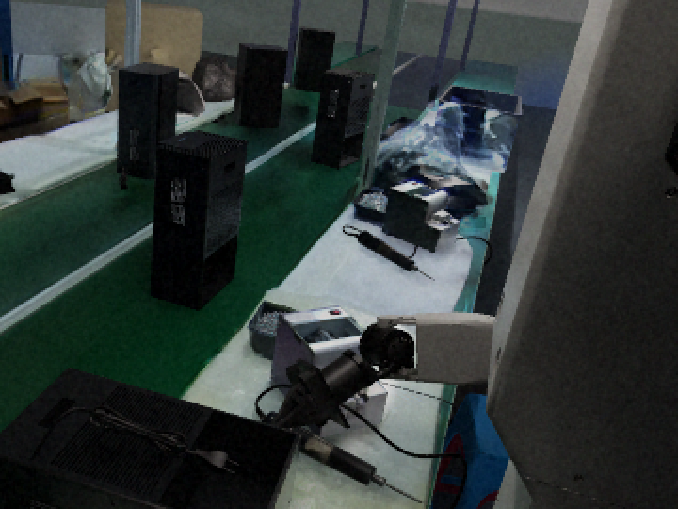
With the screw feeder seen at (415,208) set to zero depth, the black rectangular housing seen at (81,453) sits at -112.0 cm.
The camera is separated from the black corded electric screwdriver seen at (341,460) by 101.2 cm.
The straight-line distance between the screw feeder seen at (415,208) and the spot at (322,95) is 86.6 cm.
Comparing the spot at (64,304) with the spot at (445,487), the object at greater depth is the spot at (445,487).
